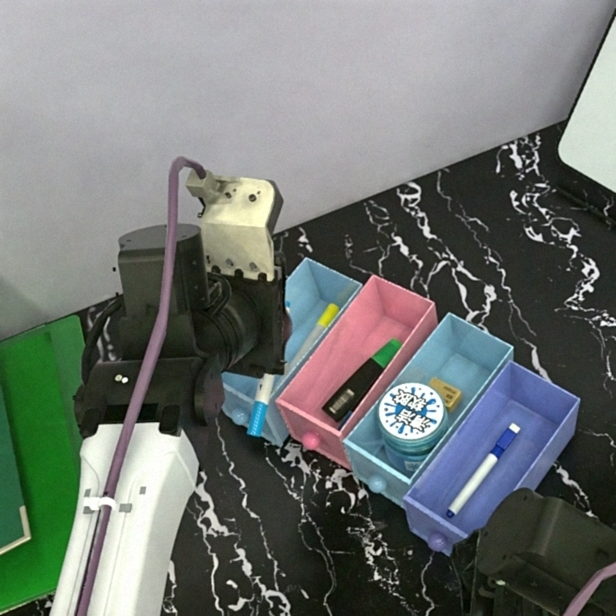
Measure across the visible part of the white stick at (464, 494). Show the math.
Actual size: about 7.4 cm
Edge pixels: (448, 517), (494, 455)
Size in pixels = sqrt((494 - 448)^2 + (517 - 455)^2) = 77 px
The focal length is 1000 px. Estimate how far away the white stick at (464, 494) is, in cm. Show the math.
Distance = focal length * actual size / size in pixels = 1000 * 7.4 / 77 = 96.1 cm
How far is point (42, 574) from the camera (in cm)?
96.0
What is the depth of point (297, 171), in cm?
110.3
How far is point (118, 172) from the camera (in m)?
1.016
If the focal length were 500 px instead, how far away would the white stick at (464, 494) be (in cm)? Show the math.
Distance = focal length * actual size / size in pixels = 500 * 7.4 / 77 = 48.1 cm
